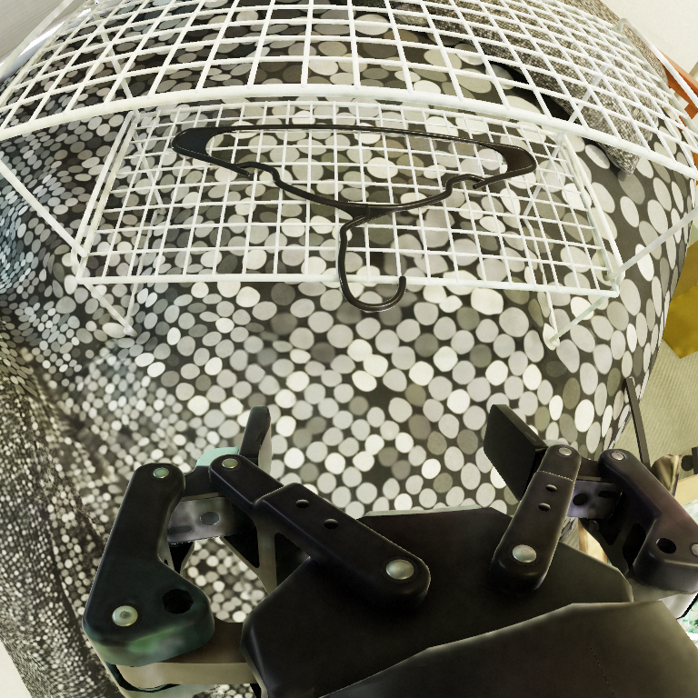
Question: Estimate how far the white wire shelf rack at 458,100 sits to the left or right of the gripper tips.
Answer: right 49 mm

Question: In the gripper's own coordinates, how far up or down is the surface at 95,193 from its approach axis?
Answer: up 114 mm

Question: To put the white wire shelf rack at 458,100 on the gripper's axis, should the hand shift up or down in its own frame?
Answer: up

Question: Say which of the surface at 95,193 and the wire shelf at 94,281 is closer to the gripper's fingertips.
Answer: the wire shelf at 94,281

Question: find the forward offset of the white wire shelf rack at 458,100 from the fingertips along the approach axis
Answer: approximately 57 mm

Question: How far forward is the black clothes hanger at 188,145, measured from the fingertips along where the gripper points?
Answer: approximately 307 mm

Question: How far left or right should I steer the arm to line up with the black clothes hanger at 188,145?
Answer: left 154 mm

